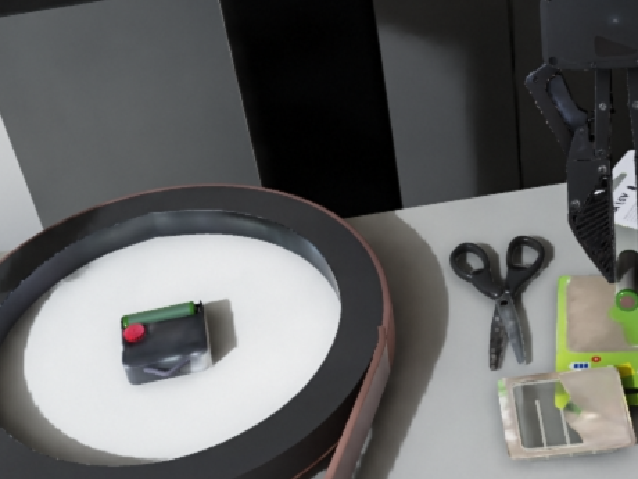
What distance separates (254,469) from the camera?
74.3 cm

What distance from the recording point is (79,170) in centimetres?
204.9

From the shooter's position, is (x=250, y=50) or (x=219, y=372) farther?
(x=250, y=50)

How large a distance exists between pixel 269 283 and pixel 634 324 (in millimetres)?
253

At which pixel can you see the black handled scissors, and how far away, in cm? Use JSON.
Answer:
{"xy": [481, 281], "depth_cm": 88.1}

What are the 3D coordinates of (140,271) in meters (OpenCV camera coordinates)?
(-0.130, 0.023, 0.935)

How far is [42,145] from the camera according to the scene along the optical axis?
201.5cm

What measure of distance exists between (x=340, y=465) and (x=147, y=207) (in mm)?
296

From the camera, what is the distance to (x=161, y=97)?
1975mm

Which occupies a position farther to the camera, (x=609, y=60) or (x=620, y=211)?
(x=620, y=211)

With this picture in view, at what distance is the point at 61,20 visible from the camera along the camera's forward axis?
188.2 cm

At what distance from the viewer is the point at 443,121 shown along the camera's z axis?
2.03 metres

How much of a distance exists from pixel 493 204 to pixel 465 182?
1.16 metres

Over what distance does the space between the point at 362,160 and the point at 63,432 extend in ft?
2.03

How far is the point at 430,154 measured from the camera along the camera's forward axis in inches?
81.59

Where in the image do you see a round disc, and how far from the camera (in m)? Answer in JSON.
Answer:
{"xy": [110, 406], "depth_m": 0.833}

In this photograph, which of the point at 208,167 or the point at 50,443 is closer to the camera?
the point at 50,443

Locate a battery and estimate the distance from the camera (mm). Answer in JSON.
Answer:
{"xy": [631, 276], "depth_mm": 730}

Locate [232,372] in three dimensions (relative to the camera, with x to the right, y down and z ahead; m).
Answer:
(-0.057, 0.088, 0.840)

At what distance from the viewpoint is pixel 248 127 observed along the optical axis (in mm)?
1335
